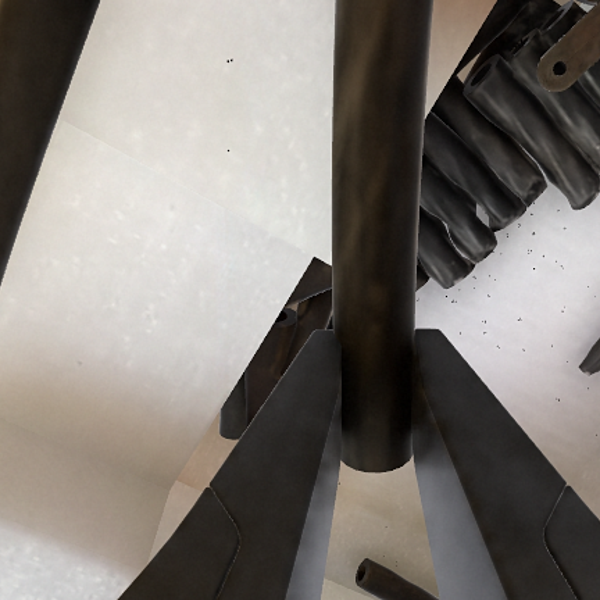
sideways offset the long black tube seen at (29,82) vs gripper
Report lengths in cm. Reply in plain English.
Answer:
The left-right offset of the long black tube seen at (29,82) with respect to the end effector is 4.8 centimeters left.
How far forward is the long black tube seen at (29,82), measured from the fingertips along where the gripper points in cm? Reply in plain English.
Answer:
Depth-wise, along the approach, the long black tube seen at (29,82) lies in front of the fingers by 1.8 centimeters.
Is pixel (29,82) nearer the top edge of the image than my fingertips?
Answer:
Yes.
